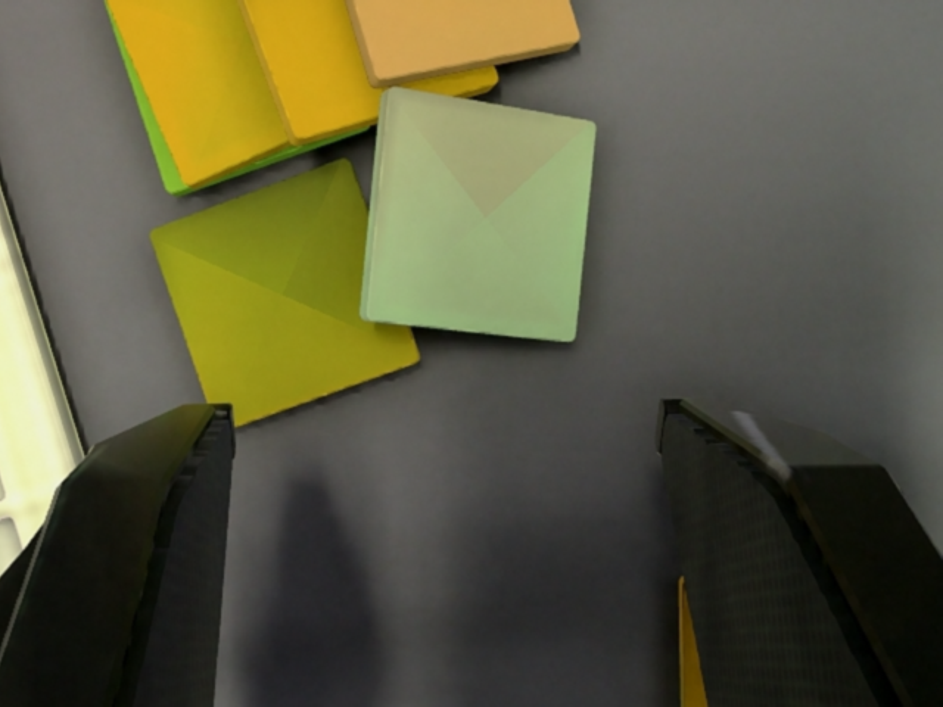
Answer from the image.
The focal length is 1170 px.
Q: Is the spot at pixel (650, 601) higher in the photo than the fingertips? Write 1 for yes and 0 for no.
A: 0.
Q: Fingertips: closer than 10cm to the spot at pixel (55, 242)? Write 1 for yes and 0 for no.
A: 1
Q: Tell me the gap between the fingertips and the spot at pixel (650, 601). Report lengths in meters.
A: 0.046m.
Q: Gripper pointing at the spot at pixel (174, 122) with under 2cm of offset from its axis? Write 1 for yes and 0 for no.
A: 0
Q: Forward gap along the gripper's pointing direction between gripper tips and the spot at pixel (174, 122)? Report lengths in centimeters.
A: 4.3cm.
